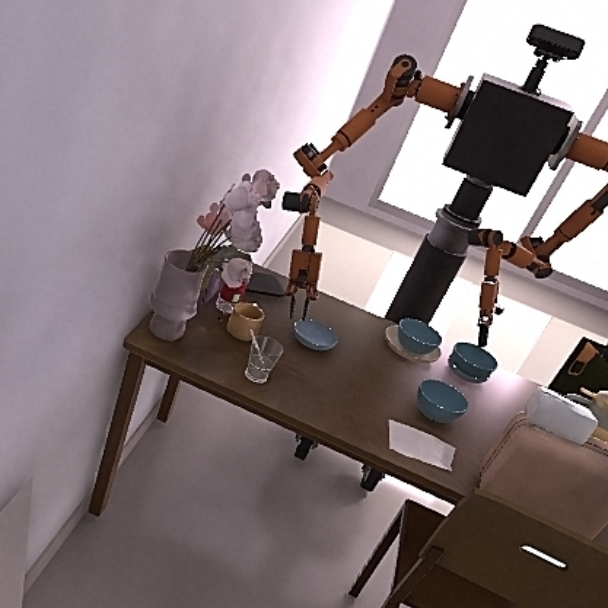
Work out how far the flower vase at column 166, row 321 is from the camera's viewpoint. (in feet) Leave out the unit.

5.9

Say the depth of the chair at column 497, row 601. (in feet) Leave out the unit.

6.1

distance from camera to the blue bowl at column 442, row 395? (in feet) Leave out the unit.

6.6

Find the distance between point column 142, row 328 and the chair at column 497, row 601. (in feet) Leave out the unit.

3.9

